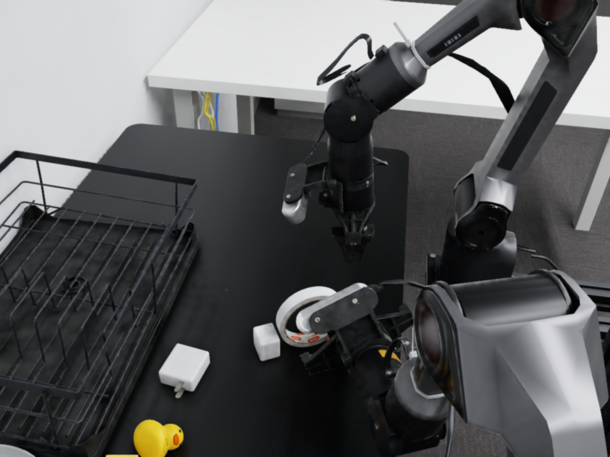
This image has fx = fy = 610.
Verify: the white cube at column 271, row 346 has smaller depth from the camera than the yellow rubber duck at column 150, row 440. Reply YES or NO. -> NO
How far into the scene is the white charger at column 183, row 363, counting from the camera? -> roughly 0.777 meters
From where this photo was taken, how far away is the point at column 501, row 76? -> roughly 1.508 meters
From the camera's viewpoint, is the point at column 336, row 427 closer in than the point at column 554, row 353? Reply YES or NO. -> NO
